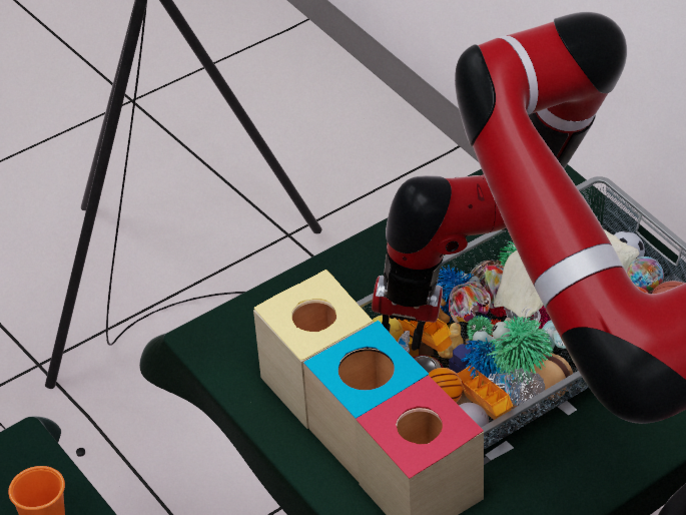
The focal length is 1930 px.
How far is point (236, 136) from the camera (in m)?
4.474
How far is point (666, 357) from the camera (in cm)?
223.2
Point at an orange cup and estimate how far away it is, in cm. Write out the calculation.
Position in the image: (29, 499)
Edges: (9, 490), (63, 490)
Span in the image = 63 - 9 = 54 px
Actual span ≈ 7.5 cm
Depth = focal length × actual span / span in the image = 1930 × 7.5 / 54 = 268.1 cm
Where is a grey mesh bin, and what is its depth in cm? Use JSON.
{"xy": [652, 218], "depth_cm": 310.3}
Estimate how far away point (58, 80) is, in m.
4.621
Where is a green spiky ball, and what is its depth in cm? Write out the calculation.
Position in the image: (525, 341)
Edges: (492, 343), (552, 349)
Span in the image = √((552 - 492)² + (349 - 343)²) = 60 px
Actual span ≈ 9.1 cm
Depth = focal length × actual span / span in the image = 1930 × 9.1 / 60 = 292.7 cm
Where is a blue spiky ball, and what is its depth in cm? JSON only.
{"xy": [481, 340], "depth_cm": 290.1}
